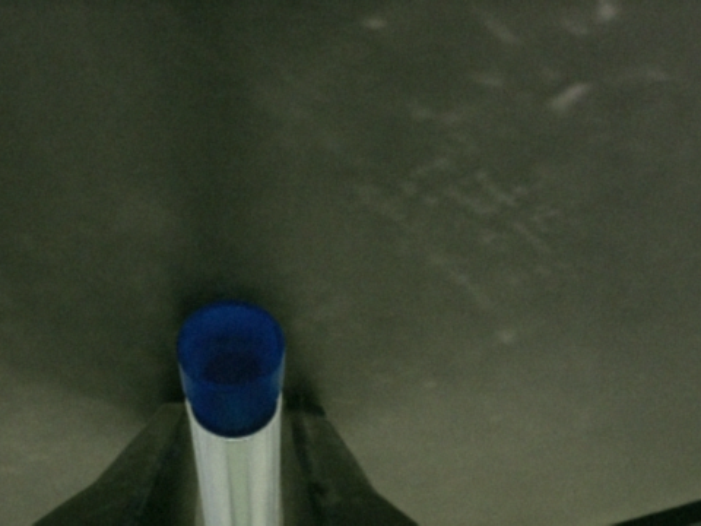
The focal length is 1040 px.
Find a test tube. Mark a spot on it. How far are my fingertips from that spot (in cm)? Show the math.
Where the fingertips would meet: pixel (236, 394), depth ≈ 14.5 cm
Test tube: pixel (253, 469), depth ≈ 13.6 cm
Forward = object depth − fingertip depth = 13.6 − 14.5 = -0.9 cm
Right of the fingertips ≈ 0.2 cm
Down from the fingertips ≈ 0.9 cm
Total distance = √(forward² + right² + down²) = √((-0.9)² + 0.2² + 0.9²) = 1.3 cm
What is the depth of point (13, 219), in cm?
11.2
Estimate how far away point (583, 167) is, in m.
0.105
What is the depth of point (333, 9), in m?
0.088
